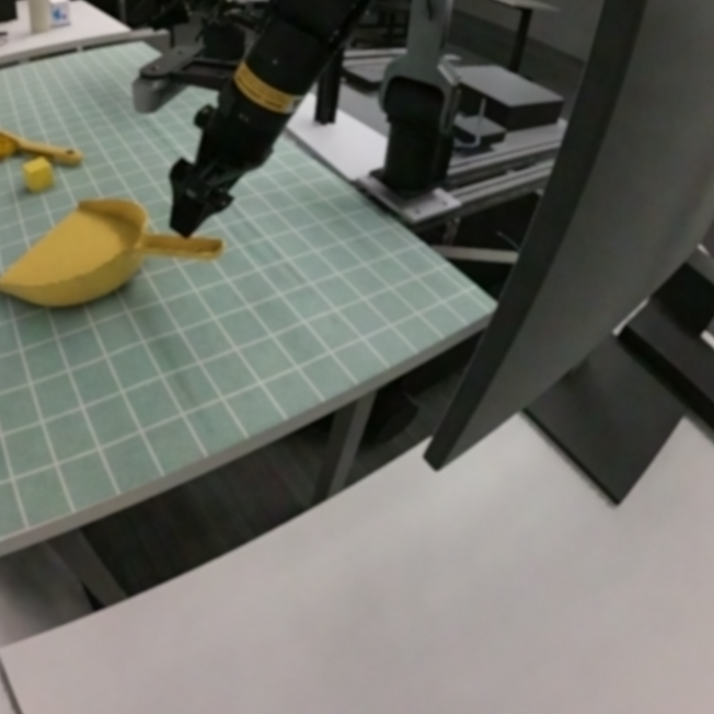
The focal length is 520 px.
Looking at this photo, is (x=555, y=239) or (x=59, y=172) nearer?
(x=555, y=239)

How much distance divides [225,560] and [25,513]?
160mm

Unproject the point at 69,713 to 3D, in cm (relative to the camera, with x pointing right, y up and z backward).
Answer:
(-17.2, -24.3, -24.8)

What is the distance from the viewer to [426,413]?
1.43m

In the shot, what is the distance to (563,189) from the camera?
0.585 feet

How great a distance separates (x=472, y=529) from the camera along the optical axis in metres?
0.40

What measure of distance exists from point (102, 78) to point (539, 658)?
1.23 meters

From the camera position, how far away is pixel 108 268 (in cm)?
47.3

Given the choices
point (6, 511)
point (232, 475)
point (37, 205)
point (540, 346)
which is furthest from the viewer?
point (232, 475)

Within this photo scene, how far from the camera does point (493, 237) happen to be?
124.5 cm

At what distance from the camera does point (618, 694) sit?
0.32 metres

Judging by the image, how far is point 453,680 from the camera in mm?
318

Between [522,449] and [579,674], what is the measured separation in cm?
21.0

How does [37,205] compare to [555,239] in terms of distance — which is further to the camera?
[37,205]

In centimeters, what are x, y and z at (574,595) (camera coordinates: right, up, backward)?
(18.1, -19.6, -37.2)

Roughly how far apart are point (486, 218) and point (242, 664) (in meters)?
1.07

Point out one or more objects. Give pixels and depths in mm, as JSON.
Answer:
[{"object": "yellow dustpan", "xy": [121, 233], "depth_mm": 563}, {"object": "yellow brush", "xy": [2, 140], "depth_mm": 662}]

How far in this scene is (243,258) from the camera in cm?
57.5
